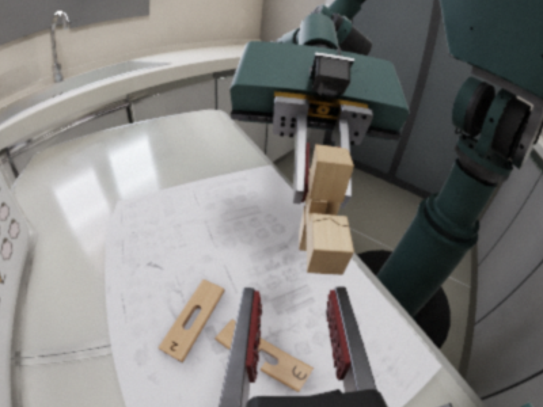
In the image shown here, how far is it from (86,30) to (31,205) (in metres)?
1.081

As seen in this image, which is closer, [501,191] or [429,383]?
[429,383]

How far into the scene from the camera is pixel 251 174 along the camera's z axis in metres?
0.434

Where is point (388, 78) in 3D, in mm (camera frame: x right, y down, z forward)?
(107, -114, 189)

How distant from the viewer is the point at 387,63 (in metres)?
0.200

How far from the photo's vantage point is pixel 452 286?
3.392ft

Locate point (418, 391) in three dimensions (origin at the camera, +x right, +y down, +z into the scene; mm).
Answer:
(144, 192, 168)

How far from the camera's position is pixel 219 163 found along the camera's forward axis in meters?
0.464

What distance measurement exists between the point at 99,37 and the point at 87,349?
1.402m

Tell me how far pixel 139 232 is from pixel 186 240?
0.073 metres

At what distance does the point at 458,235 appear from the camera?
375 millimetres

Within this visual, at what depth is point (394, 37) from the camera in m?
1.209

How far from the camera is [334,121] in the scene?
199 mm

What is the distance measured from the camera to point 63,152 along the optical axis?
1.568ft

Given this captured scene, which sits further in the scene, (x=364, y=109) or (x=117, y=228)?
(x=117, y=228)

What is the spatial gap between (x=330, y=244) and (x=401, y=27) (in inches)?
68.00
